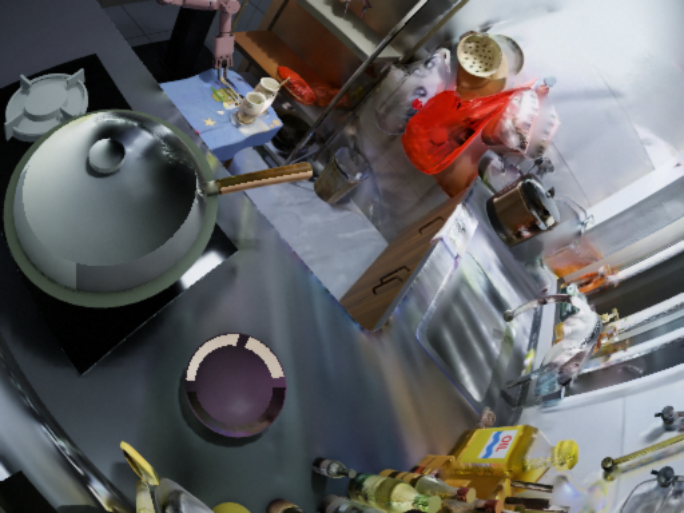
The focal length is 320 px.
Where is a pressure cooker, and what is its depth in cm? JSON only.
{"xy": [519, 203], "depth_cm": 122.0}
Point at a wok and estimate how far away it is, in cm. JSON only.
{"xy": [187, 261], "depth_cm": 42.7}
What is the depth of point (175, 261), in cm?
41.0
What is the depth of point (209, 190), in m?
0.481
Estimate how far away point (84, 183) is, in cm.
31.0
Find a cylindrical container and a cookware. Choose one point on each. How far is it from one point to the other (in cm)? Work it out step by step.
Cylindrical container: pixel (341, 182), depth ≈ 182.2 cm
Cookware: pixel (102, 198), depth ≈ 32.1 cm
Offset in the image plane ≈ 46.4 cm
Depth offset = 182.2 − 32.1 = 150.1 cm
Total distance = √(offset in the image plane² + depth offset²) = √(46.4² + 150.1²) = 157.1 cm
